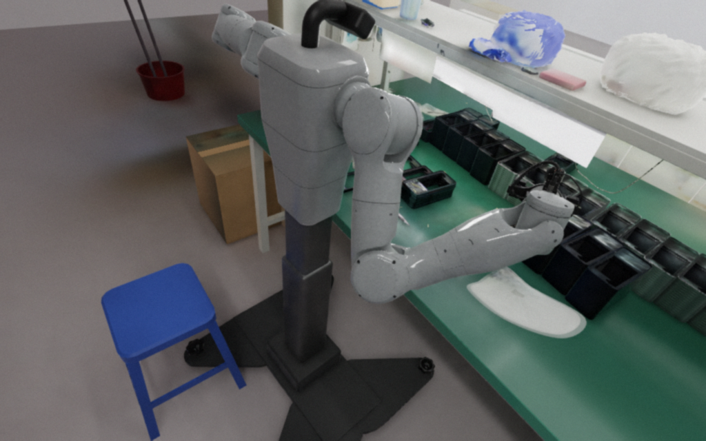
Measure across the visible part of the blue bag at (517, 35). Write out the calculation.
Actual size ~ 14.3 cm
Edge pixels: (511, 63), (524, 9)
Apparent size = sqrt((524 - 511)**2 + (63 - 9)**2) = 56 px
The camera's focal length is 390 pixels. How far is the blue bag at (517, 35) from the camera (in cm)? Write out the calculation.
Depth = focal length * actual size / apparent size = 390 * 14.3 / 56 = 99.6 cm
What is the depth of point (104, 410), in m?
1.384
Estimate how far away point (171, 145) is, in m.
2.664
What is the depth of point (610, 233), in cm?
105.3
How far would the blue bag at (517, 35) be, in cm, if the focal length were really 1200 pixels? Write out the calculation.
Depth = focal length * actual size / apparent size = 1200 * 14.3 / 56 = 306.4 cm
